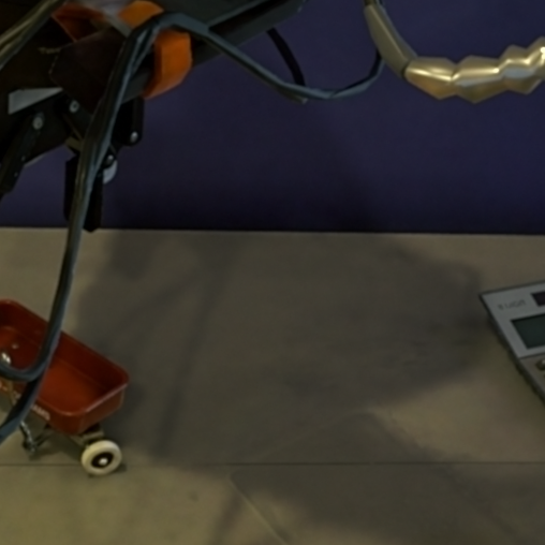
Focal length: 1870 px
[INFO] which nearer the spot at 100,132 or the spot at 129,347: spot at 100,132
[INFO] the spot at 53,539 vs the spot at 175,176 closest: spot at 53,539
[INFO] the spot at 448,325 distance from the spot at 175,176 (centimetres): 19.9
